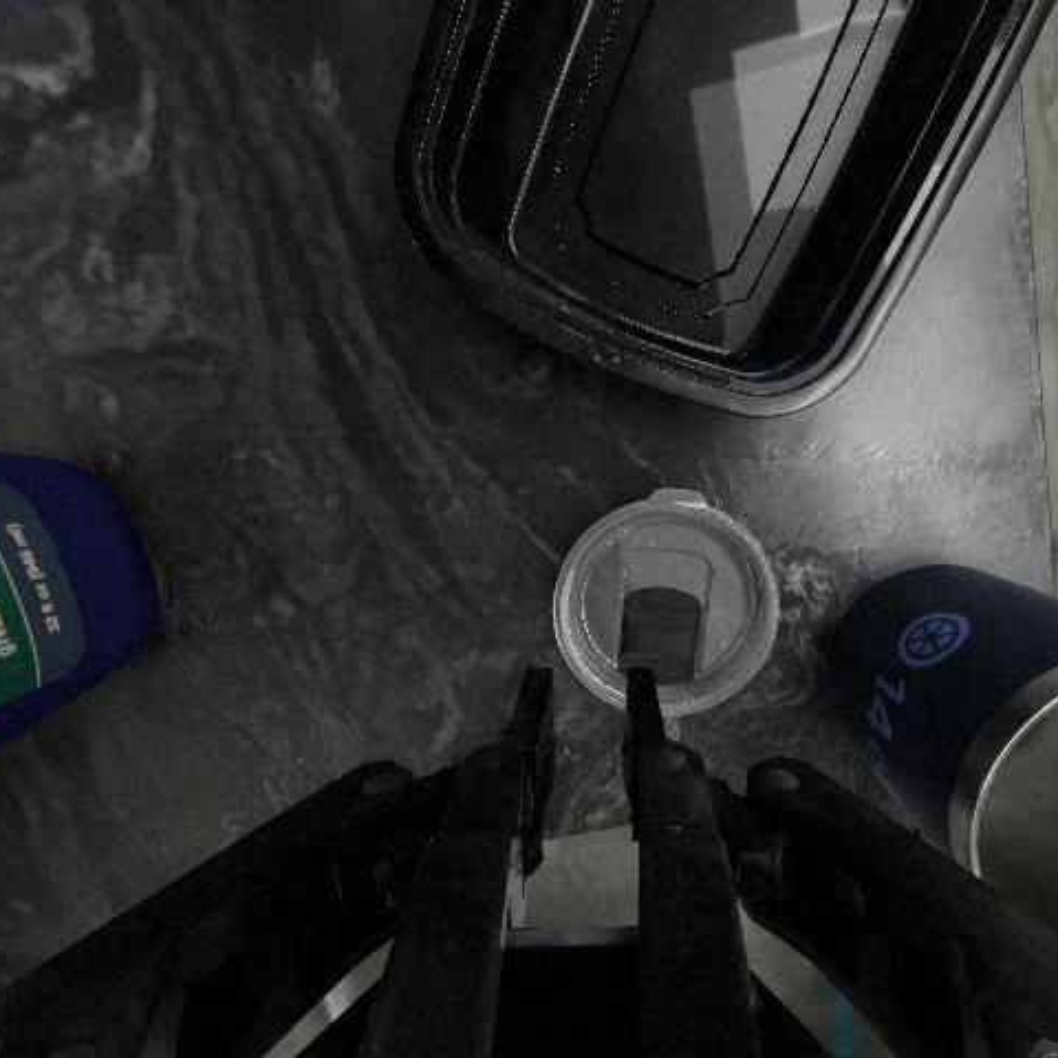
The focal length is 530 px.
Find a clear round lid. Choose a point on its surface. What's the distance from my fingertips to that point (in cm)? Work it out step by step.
Where the fingertips would meet: pixel (589, 704), depth ~ 14.4 cm
Clear round lid: pixel (682, 616), depth ~ 21.8 cm
Forward = object depth - fingertip depth = 21.8 - 14.4 = 7.4 cm
Right of the fingertips ~ 3.5 cm
Down from the fingertips ~ -1.1 cm
Total distance = sqrt(forward**2 + right**2 + down**2) = sqrt(7.4**2 + 3.5**2 + (-1.1)**2) = 8.3 cm
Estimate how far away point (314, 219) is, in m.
0.202
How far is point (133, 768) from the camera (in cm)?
24.2
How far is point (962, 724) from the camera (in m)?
0.142
